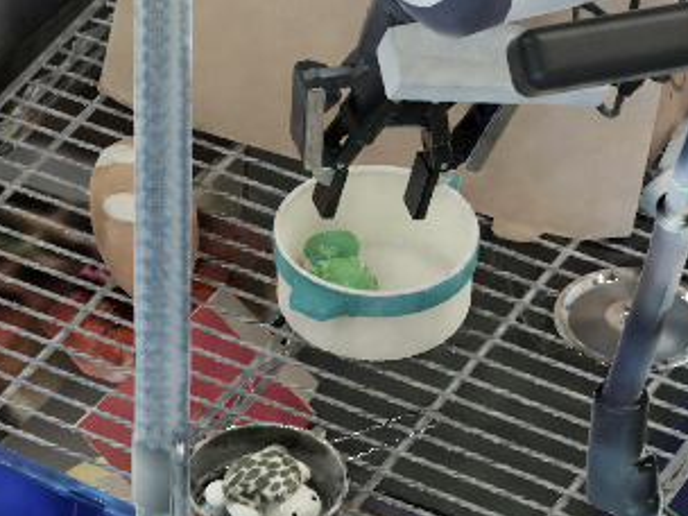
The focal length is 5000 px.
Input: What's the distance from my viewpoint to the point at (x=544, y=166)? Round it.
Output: 10 ft.
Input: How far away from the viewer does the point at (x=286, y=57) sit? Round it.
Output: 10 ft.
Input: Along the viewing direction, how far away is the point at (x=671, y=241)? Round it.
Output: 8 ft.
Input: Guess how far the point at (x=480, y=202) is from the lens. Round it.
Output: 10 ft.
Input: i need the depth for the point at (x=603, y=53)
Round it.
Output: 7 ft.
